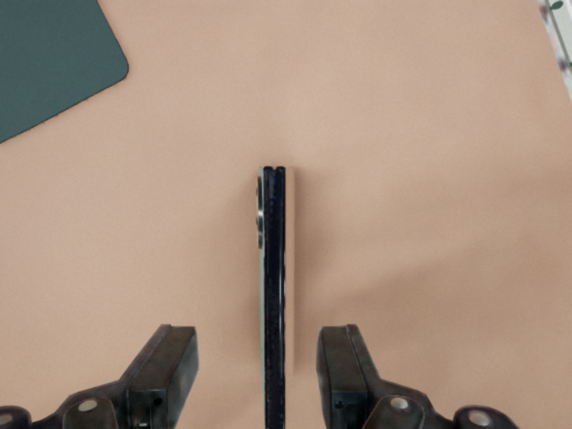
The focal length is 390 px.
[request] Is the black phone at <281, 230> less than 12 cm from the camera? Answer yes or no.
[reply] No.
[request] What's the distance from my viewpoint to the spot at <243, 47>? In centimeters, please.
[reply] Roughly 26.8 cm.
[request] depth from camera for the spot at <455, 257>
In centimeters, please.
[reply] I'd estimate 29.0 cm.
[request] The spot at <128, 371> and the spot at <311, 225>: which of them is farther from the lens?
[reply] The farther one is the spot at <311, 225>.
[request] How far is the spot at <542, 125> from where the picture was taken? In centimeters, please.
[reply] The depth is 27.7 cm.
[request] Check: the spot at <477, 116> nearer than 10 cm to camera? Answer yes or no.
[reply] No.
